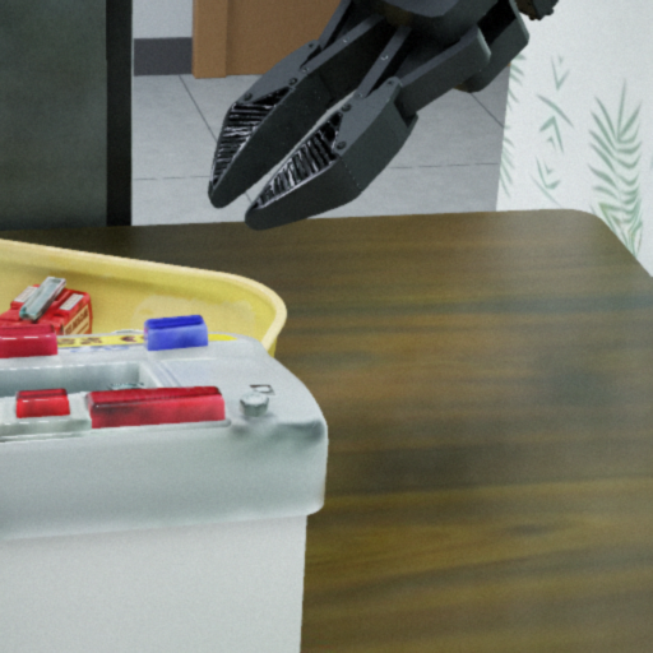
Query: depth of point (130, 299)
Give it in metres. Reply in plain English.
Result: Looking through the camera, point (130, 299) is about 1.148 m away.
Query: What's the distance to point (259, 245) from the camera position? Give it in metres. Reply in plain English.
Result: The depth at point (259, 245) is 1.337 m.
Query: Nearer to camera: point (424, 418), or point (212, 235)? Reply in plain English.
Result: Checking point (424, 418) against point (212, 235), the one with less depth is point (424, 418).
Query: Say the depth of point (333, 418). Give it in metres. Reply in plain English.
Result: The z-distance from the camera to point (333, 418) is 1.110 m.
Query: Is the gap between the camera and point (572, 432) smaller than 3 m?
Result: Yes
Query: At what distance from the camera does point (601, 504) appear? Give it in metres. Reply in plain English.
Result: Seen from the camera, point (601, 504) lies at a depth of 1.037 m.
